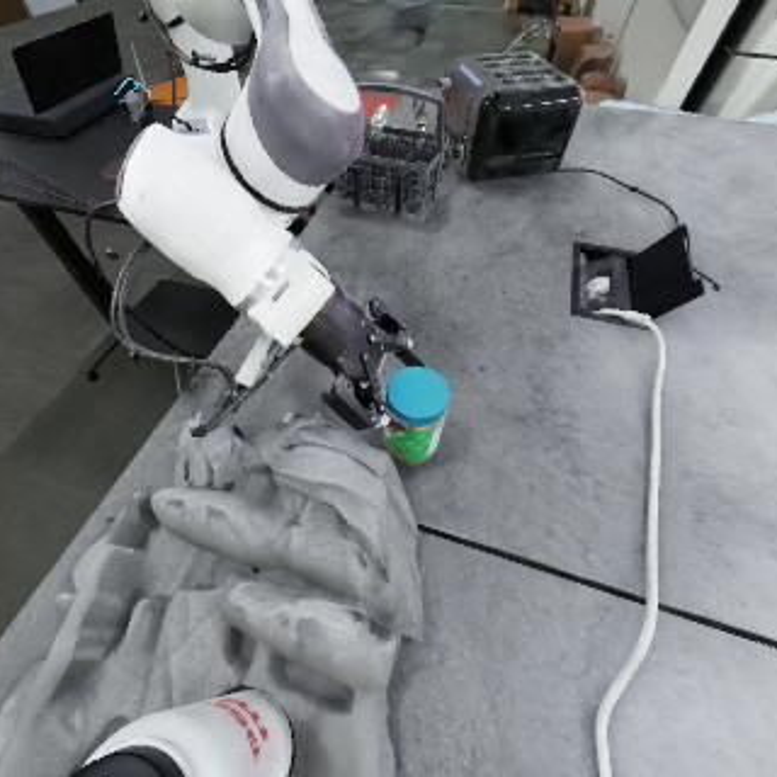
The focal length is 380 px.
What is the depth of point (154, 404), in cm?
173.2
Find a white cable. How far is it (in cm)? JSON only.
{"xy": [622, 673], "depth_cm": 36.9}
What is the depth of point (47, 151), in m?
1.055
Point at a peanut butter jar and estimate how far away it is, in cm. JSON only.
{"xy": [399, 447], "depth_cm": 48.1}
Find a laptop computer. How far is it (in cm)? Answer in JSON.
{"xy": [44, 98], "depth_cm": 102.4}
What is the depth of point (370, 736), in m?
0.326
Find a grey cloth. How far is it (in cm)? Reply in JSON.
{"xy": [248, 554], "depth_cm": 38.8}
